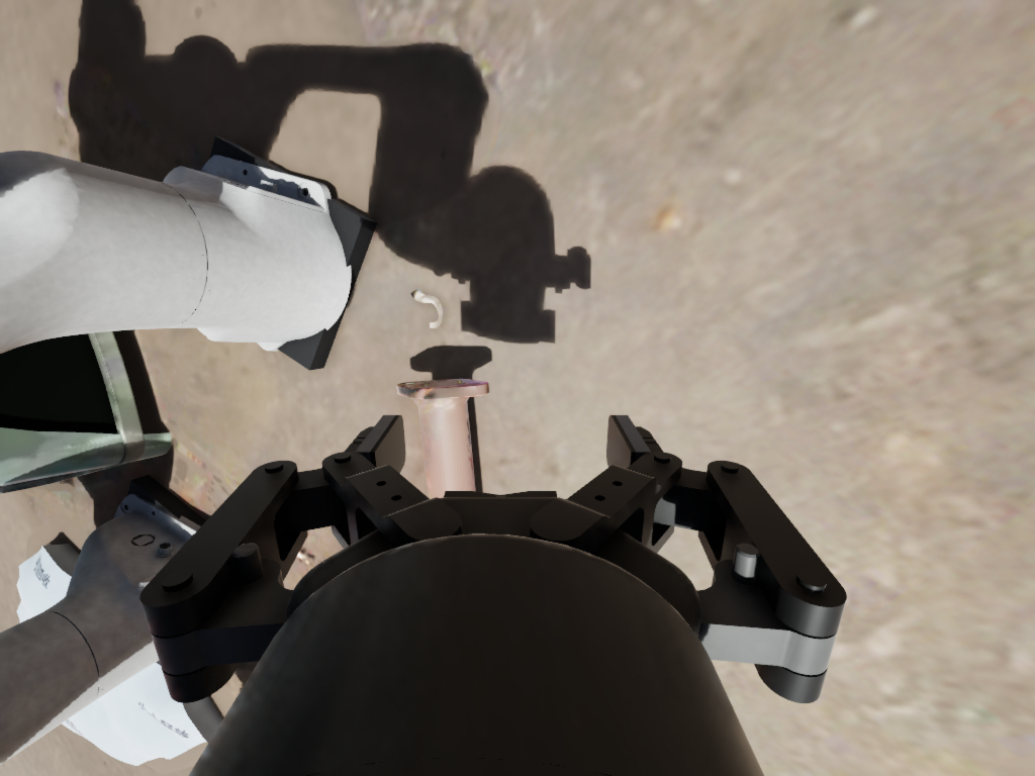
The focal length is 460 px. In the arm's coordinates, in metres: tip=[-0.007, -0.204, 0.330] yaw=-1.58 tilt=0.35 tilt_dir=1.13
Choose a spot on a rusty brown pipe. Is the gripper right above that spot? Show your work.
Rusty brown pipe: at (454, 444)
Spot straight below the gripper: (595, 367)
Error right in the image ≈ -0.107 m
Error up in the image ≈ -0.062 m
Image right, in the arm's axes = (cos(yaw), sin(yaw)) = (cos(-1.58), sin(-1.58)) = (-0.009, -1.000)
Image up, in the arm's axes = (-sin(yaw), cos(yaw)) = (1.000, -0.009)
Move = error right × image right + error up × image up = -0.107 × (-0.009, -1.000) + (-0.062) × (1.000, -0.009) = (-0.061, 0.108) m
New position = tip + move = (-0.007, -0.204) + (-0.061, 0.108) = (-0.068, -0.096) m
Distance to move = √((-0.061)² + 0.108²) = 0.124 m
Lined up (within 0.02 m)? 0.124 ≥ 0.02, so no
